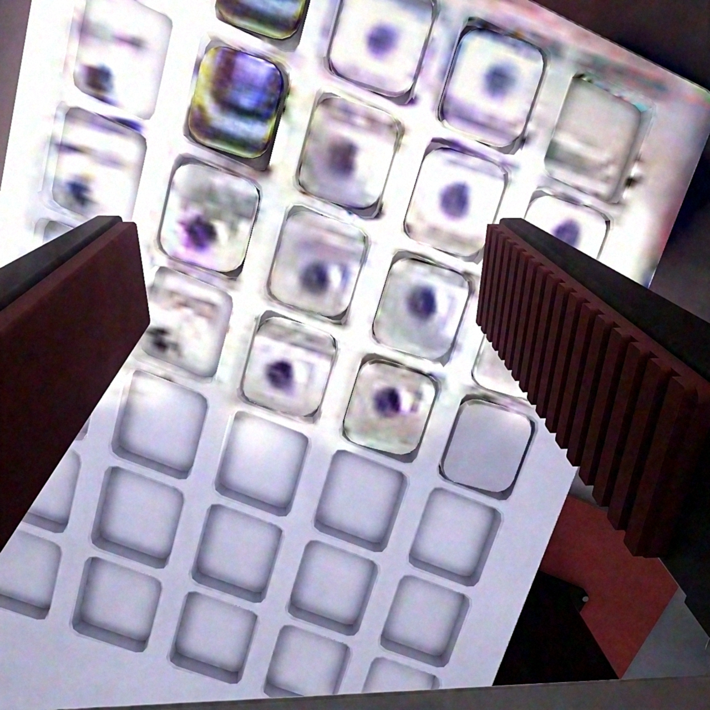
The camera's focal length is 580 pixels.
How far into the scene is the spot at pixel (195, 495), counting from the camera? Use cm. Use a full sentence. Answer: The spot at pixel (195, 495) sits 33.5 cm from the camera.
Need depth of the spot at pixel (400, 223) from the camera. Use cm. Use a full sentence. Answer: The camera sees the spot at pixel (400, 223) at a depth of 30.7 cm.
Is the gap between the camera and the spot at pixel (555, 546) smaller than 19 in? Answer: no
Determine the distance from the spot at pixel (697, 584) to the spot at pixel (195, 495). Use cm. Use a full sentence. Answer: The Euclidean distance from the spot at pixel (697, 584) to the spot at pixel (195, 495) measures 31.1 cm.
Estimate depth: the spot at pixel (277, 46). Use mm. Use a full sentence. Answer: In camera coordinates, the spot at pixel (277, 46) has a depth of 297 mm.
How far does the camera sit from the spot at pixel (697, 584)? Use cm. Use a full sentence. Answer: In camera coordinates, the spot at pixel (697, 584) has a depth of 5.8 cm.
